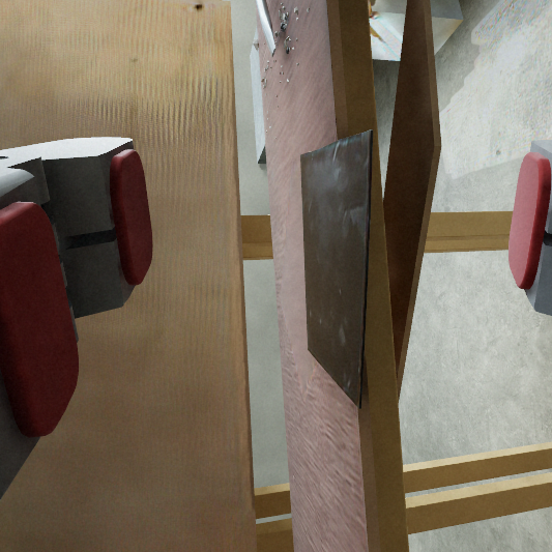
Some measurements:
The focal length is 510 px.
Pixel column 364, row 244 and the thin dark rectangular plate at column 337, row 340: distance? about 5.3 cm
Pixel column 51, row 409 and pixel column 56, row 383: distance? about 0.4 cm
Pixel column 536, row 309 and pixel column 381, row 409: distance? about 17.8 cm
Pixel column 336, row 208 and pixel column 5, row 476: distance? about 15.8 cm
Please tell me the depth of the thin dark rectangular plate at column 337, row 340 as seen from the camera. about 21.0 cm
